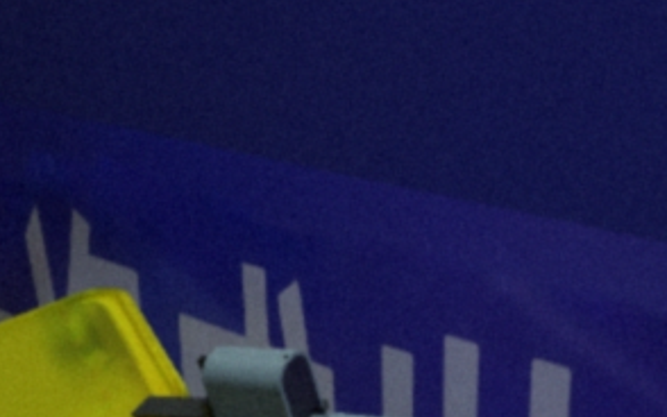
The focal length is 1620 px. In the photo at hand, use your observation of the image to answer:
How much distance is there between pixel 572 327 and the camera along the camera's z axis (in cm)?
131.7

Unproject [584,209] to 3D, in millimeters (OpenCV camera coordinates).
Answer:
(202, 1, 1298)

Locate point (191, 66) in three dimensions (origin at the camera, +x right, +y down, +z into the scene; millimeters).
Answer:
(-151, -151, 1758)

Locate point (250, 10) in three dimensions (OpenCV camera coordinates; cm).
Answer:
(-8.3, -20.1, 166.9)

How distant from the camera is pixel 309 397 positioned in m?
1.37

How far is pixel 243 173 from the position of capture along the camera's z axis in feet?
5.52

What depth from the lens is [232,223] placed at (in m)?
1.71

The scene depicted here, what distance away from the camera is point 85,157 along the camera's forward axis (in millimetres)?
1957

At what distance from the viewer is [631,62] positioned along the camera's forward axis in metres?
1.26

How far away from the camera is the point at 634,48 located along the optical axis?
1.26 m

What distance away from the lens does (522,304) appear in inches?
53.62

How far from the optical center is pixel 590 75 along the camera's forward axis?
1.29 meters

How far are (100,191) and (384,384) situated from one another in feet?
1.81
